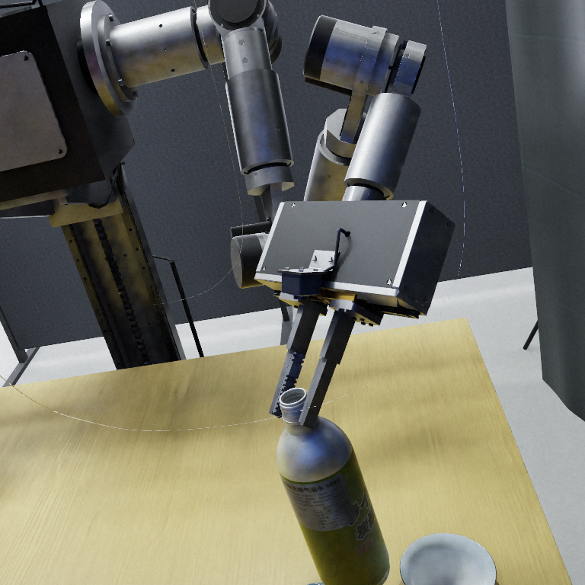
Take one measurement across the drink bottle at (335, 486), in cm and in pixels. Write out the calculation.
Physical size: about 6.4 cm
Edge pixels: (290, 502), (363, 478)
Apparent size = sqrt((363 - 290)^2 + (502 - 478)^2) = 77 px
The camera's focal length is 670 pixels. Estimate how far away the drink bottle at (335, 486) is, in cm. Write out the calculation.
Distance from the camera = focal length * physical size / apparent size = 670 * 6.4 / 77 = 55.7 cm
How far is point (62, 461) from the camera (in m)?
0.975
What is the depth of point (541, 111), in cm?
151.0
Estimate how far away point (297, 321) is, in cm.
56.5
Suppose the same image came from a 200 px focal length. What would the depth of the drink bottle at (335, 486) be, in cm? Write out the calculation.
Distance from the camera = focal length * physical size / apparent size = 200 * 6.4 / 77 = 16.6 cm
